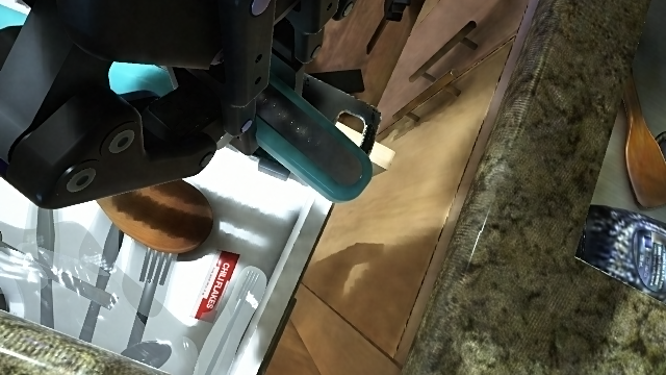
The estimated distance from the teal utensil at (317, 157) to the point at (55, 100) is 9.5 cm.
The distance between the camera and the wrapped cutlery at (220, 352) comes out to 32.9 cm.
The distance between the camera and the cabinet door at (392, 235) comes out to 52.1 cm.
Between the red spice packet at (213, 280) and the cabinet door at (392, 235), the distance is 25.8 cm.
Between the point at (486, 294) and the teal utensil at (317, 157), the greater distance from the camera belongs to the point at (486, 294).
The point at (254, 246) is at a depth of 36.9 cm.
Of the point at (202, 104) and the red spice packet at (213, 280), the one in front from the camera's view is the point at (202, 104).
